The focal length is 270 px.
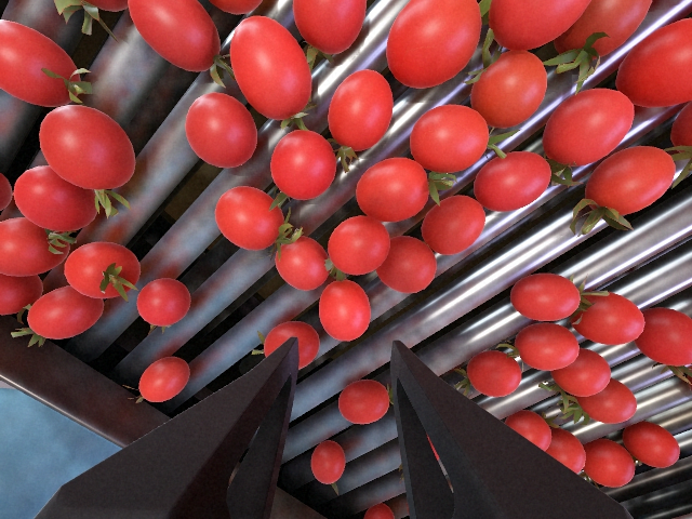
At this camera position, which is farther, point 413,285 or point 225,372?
point 225,372

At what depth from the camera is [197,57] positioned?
0.096 meters

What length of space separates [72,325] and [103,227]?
2.15 inches

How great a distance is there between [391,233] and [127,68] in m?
0.131

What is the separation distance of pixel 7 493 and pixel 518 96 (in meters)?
0.273

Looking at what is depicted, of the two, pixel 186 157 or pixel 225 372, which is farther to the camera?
pixel 225 372

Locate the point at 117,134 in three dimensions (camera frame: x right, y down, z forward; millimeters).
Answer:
(-92, -50, 108)

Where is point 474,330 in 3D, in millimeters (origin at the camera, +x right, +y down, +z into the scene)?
(78, 43, 163)

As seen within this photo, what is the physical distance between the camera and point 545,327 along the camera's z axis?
14.9 centimetres

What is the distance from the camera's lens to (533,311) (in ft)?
0.435

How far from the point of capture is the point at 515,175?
0.346 feet

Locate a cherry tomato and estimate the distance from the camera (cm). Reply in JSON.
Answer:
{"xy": [344, 317], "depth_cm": 12.8}

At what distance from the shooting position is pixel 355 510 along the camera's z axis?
0.240 metres

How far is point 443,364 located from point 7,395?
9.18 inches

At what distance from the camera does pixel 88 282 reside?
0.397ft

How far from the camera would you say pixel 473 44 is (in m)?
0.088

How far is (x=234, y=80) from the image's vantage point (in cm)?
10.6

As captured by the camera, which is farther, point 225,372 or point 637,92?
point 225,372
